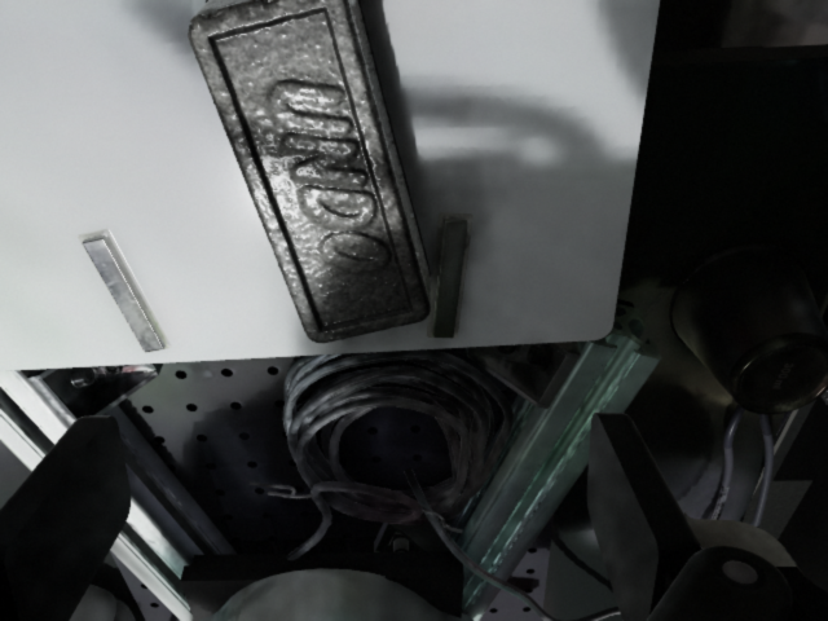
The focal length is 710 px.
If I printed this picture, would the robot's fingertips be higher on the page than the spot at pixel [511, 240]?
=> No
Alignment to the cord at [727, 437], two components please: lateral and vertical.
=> Right by 195 mm, down by 148 mm
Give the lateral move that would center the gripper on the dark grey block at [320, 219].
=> Left by 23 mm
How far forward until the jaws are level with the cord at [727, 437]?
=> 235 mm
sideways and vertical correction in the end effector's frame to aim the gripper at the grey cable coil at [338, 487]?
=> Left by 32 mm, down by 166 mm
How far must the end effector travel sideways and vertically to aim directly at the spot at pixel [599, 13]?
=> Right by 73 mm, up by 81 mm
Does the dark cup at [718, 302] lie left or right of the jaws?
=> Right
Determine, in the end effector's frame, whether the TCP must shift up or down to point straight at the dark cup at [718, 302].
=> Down
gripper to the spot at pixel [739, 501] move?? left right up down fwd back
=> Right by 231 mm, down by 221 mm, forward by 274 mm
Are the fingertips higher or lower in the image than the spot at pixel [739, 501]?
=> Higher
